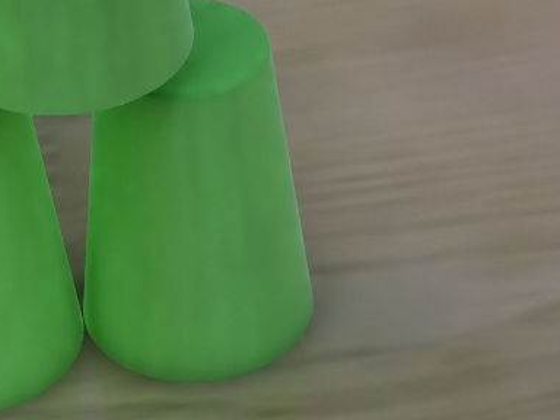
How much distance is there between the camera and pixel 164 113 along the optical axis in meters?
0.596

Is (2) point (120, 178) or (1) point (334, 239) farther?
(1) point (334, 239)

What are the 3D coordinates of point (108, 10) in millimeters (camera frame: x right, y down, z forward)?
(-39, -45, 561)

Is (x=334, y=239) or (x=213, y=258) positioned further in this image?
(x=334, y=239)

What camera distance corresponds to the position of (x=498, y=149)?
2.337ft

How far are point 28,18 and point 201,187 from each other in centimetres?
7.2

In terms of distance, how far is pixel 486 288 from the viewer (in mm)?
666

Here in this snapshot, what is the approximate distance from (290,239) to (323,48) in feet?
0.428

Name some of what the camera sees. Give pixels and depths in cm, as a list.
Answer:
- green cup (153, 271): 62.2 cm

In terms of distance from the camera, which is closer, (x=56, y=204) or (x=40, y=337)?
(x=40, y=337)

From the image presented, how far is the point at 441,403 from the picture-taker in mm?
631

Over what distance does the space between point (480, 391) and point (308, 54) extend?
0.155 m

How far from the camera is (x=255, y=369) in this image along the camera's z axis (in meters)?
0.643

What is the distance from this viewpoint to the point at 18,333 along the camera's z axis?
0.624 m

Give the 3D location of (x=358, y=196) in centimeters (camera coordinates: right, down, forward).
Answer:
(2.2, -0.4, 69.7)

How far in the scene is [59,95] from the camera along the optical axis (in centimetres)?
57.0

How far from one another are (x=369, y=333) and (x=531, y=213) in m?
0.067

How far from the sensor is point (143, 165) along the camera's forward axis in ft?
1.989
